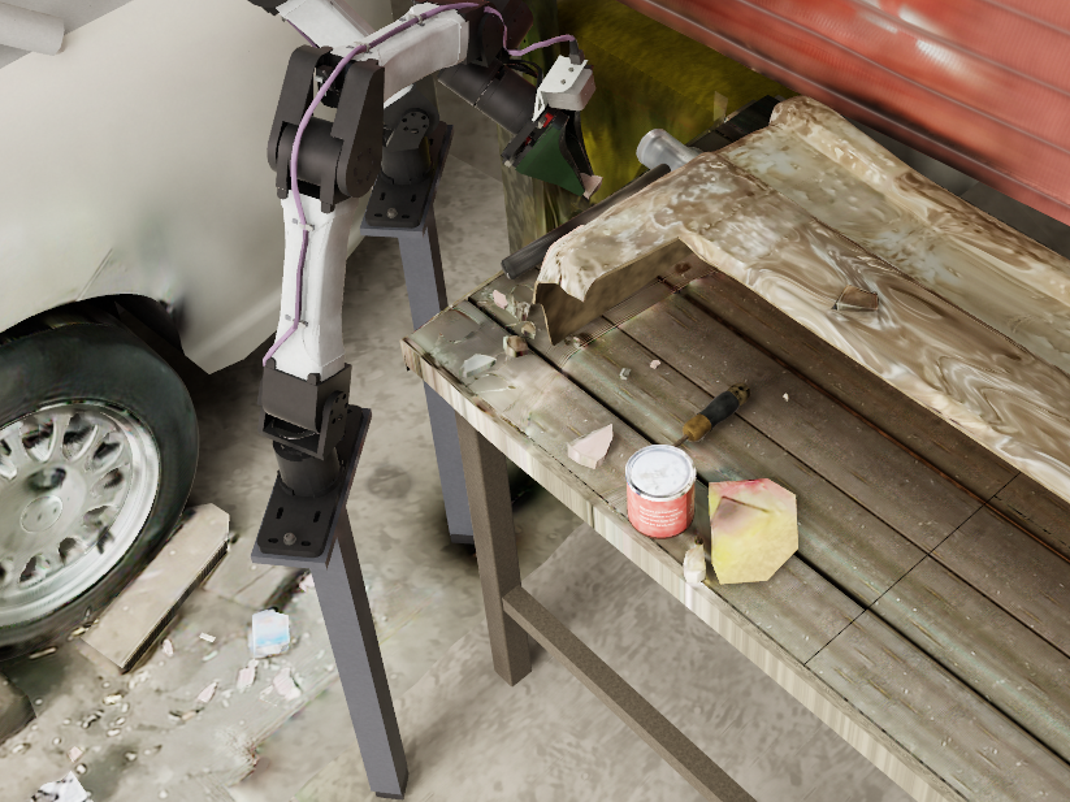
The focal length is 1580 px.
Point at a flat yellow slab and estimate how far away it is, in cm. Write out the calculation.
Location: (744, 510)
Endpoints: (711, 533), (796, 527)
Size in pixels = sqrt((796 - 711)**2 + (533 - 527)**2) = 85 px
Physical size ~ 8.7 cm
Distance from the camera = focal length * physical size / size in pixels = 1580 * 8.7 / 85 = 161.7 cm
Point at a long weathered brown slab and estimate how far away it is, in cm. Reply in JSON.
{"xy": [1019, 342], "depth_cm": 151.6}
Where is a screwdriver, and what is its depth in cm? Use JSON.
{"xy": [728, 406], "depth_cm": 171.1}
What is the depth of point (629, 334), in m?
1.829
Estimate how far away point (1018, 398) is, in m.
1.436
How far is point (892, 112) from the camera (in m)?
1.795
